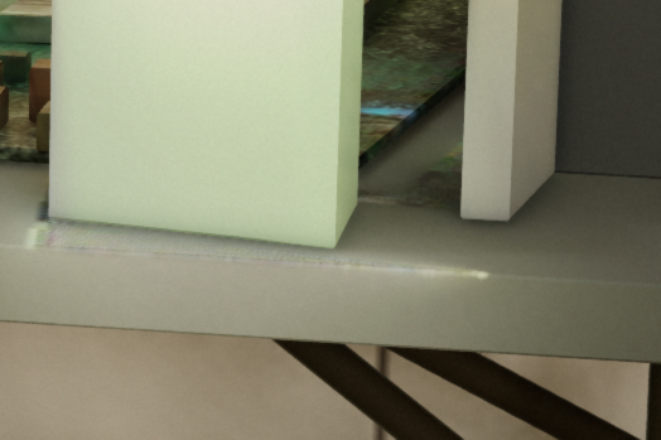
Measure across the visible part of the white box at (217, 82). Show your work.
True size ≈ 16.3 cm
Edges: (50, 68), (360, 95)
Size in pixels = √((360 − 50)² + (95 − 68)²) = 311 px
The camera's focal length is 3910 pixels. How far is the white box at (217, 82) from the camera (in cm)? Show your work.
Distance from the camera = focal length × true size / size in pixels = 3910 × 16.3 / 311 = 204.9 cm
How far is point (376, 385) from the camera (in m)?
2.279
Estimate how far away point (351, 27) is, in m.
2.034
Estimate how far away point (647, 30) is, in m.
2.158
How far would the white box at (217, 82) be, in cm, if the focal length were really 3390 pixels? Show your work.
Distance from the camera = focal length × true size / size in pixels = 3390 × 16.3 / 311 = 177.7 cm
